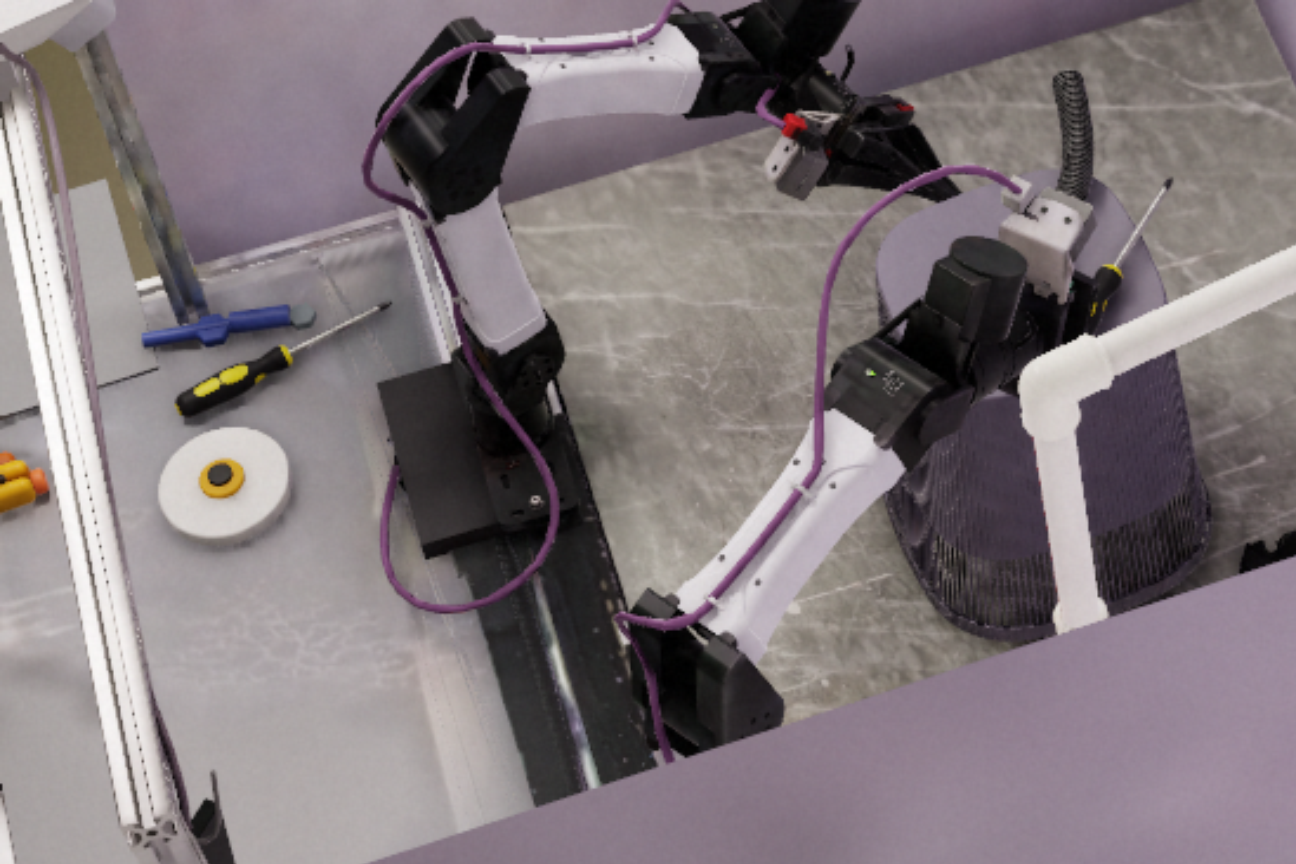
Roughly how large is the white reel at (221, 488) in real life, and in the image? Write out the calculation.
Real size ≈ 11.4 cm
Edge pixels: (165, 516), (285, 457)
Size in the image = √((285 - 165)² + (516 - 457)²) = 134 px
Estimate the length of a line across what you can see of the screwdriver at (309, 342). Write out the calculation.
Real size ≈ 20.9 cm
Edge pixels: (177, 409), (391, 302)
Size in the image = √((391 - 177)² + (409 - 302)²) = 239 px
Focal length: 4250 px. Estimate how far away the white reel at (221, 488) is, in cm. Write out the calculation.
Depth = focal length × real size / size in the image = 4250 × 11.4 / 134 = 361.6 cm
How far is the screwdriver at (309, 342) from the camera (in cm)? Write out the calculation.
Depth = focal length × real size / size in the image = 4250 × 20.9 / 239 = 371.7 cm
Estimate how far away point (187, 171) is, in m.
3.718
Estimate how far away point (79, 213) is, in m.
3.861
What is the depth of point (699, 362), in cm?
367.4
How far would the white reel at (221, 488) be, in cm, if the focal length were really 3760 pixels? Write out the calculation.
Depth = focal length × real size / size in the image = 3760 × 11.4 / 134 = 319.9 cm
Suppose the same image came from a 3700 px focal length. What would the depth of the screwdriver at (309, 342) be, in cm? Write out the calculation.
Depth = focal length × real size / size in the image = 3700 × 20.9 / 239 = 323.6 cm
